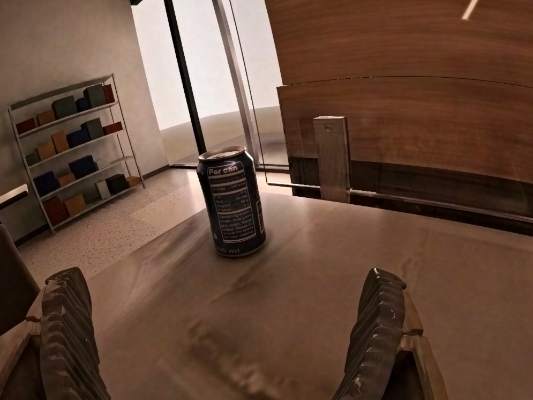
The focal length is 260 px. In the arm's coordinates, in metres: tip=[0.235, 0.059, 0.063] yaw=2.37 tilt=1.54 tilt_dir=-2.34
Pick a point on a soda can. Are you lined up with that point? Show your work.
Soda can: at (247, 235)
Going straight down, the gripper lands at: (253, 376)
Offset right in the image ≈ 0.009 m (measured in the arm's xy plane; from this camera angle, the point appears left of the landing spot)
Offset up in the image ≈ 0.156 m
Image right, in the arm's axes = (cos(yaw), sin(yaw)) = (cos(2.37), sin(2.37)) = (-0.717, 0.697)
Image up, in the arm's axes = (-sin(yaw), cos(yaw)) = (-0.697, -0.717)
Move = offset right × image right + offset up × image up = 0.009 × (-0.717, 0.697) + 0.156 × (-0.697, -0.717) = (-0.115, -0.106) m
New position = tip + move = (0.235, 0.059) + (-0.115, -0.106) = (0.120, -0.047) m
Distance to move = √((-0.115)² + (-0.106)²) = 0.156 m
Lined up (within 0.02 m)? 0.156 ≥ 0.02, so no
